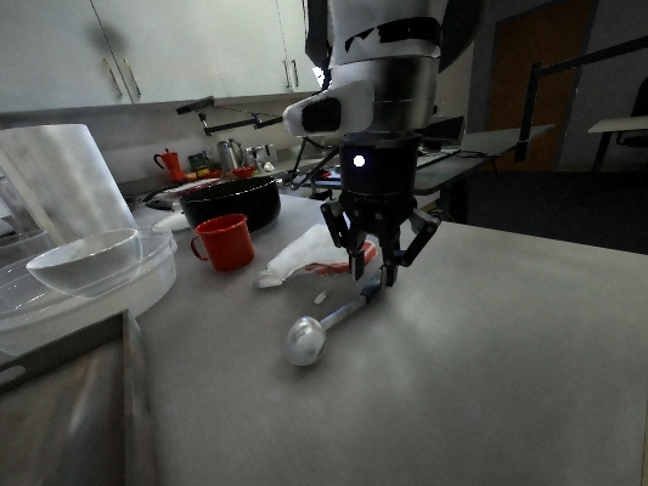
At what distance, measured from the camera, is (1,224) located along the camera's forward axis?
1.485ft

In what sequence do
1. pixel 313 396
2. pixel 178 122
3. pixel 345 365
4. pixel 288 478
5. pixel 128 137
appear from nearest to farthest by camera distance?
1. pixel 288 478
2. pixel 313 396
3. pixel 345 365
4. pixel 128 137
5. pixel 178 122

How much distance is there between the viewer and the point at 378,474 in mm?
152

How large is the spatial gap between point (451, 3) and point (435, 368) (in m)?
0.33

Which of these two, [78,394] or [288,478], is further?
[78,394]

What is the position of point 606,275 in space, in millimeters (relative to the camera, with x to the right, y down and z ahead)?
(320, 37, 286)

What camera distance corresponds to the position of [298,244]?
0.43 m

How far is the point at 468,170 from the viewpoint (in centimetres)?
64.7

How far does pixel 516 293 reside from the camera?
0.916 ft

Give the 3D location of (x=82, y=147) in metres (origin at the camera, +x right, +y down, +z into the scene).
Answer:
(-0.444, -0.174, 0.425)

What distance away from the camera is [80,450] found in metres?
0.18

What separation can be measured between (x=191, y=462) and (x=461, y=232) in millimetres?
460

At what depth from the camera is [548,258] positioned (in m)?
0.33

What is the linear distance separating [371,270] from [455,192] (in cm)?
121.8

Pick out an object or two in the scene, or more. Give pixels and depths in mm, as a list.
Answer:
- utensil (306, 332): 213 mm
- kettle (225, 148): 1676 mm
- clear plastic bowl (12, 287): 358 mm
- red striped white towel (294, 261): 381 mm
- white paper towel roll (44, 165): 392 mm

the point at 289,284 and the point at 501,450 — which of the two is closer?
the point at 501,450

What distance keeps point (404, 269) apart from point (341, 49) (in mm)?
272

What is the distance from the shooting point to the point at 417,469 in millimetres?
152
